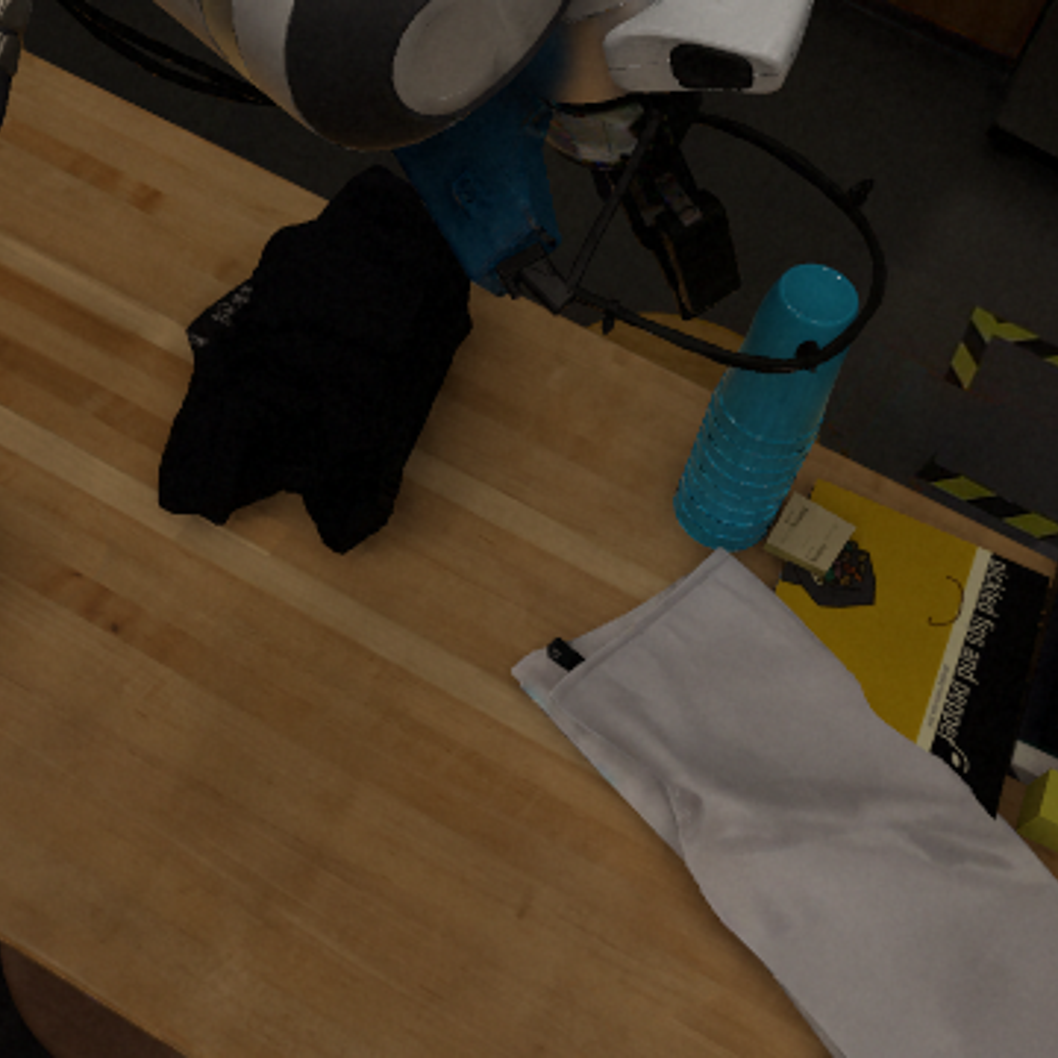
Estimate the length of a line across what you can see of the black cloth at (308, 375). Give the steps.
True size ≈ 26.2 cm
Endpoints: (255, 502), (394, 176)
Size in pixels = sqrt((394 - 255)^2 + (502 - 176)^2) = 354 px
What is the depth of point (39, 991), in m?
0.988
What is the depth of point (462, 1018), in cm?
70.9
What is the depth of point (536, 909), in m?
0.747
